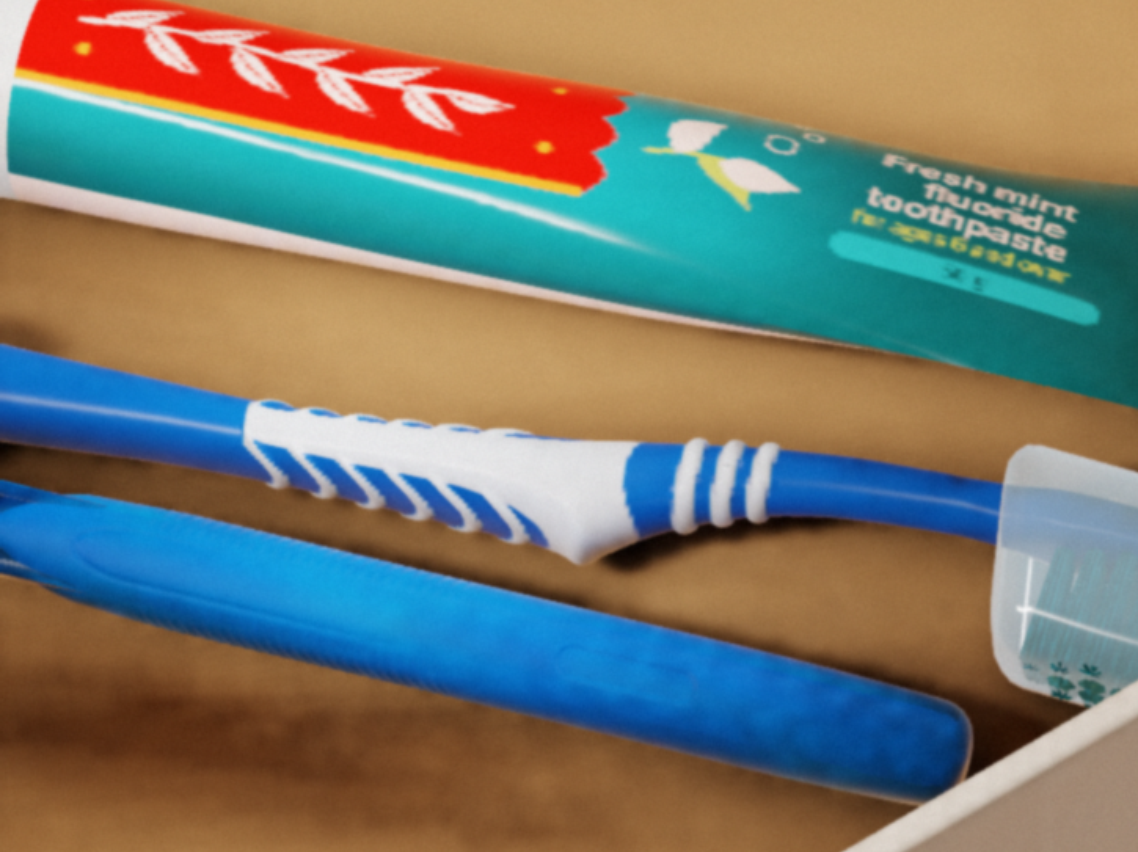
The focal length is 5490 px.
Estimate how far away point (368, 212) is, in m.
0.52
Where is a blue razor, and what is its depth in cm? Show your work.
Pixel: (186, 551)
Opposite edges: (466, 700), (493, 586)
Span in pixels = sqrt((493 - 466)^2 + (700 - 586)^2) = 117 px
True span ≈ 1.1 cm
Depth = focal length * true span / span in pixels = 5490 * 1.1 / 117 = 51.6 cm
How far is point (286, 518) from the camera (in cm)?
53.0
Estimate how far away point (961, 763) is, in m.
0.51
